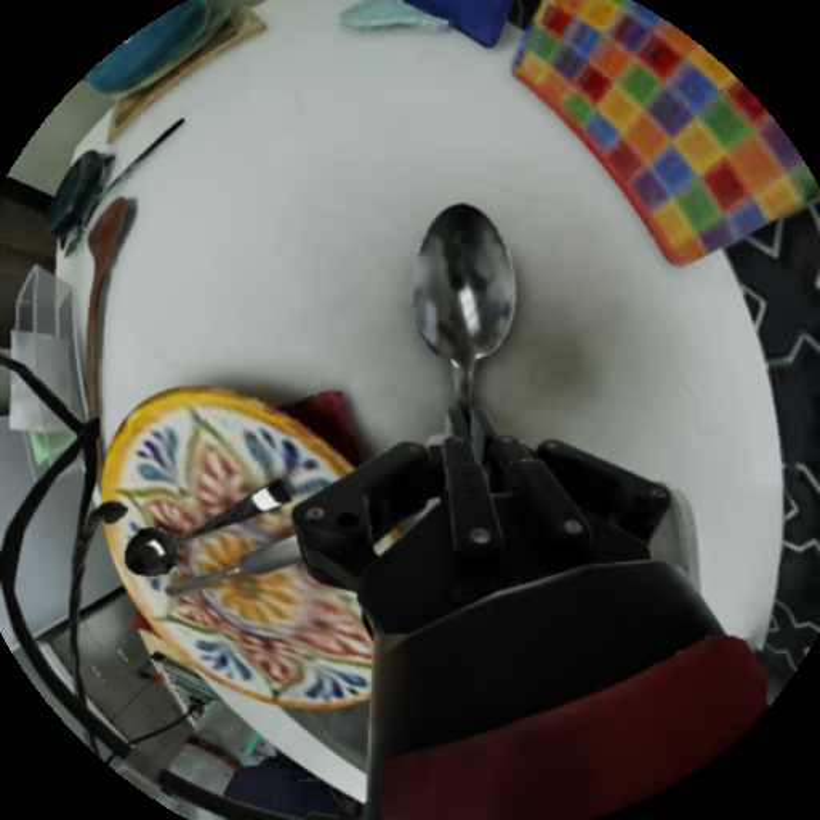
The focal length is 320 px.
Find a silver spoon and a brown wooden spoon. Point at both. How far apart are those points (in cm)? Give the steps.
Silver spoon: pixel (470, 298), depth ≈ 16.5 cm
Brown wooden spoon: pixel (103, 253), depth ≈ 19.2 cm
Gap across the image ≈ 35.9 cm
Depth gap = 19.2 - 16.5 = 2.7 cm
Distance = sqrt(gap across the image^2 + depth gap^2) = sqrt(35.9^2 + 2.7^2) = 36.0 cm
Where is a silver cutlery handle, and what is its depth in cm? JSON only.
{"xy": [257, 559], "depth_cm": 16.8}
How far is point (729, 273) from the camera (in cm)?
15.8
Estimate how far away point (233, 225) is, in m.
0.189
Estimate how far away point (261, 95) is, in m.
0.182
